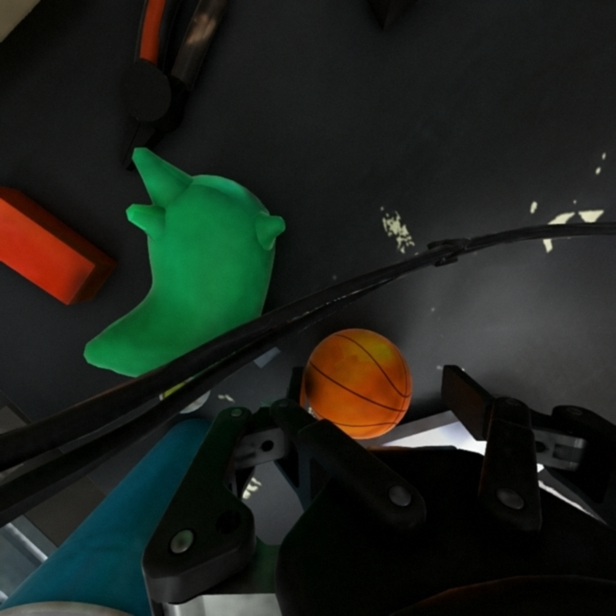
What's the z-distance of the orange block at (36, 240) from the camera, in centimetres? 15.7
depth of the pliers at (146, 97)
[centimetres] 14.5
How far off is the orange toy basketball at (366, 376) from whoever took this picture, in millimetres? 132
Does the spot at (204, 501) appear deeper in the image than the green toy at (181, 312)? no
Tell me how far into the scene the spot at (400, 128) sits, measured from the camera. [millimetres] 162
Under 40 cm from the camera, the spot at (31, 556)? yes
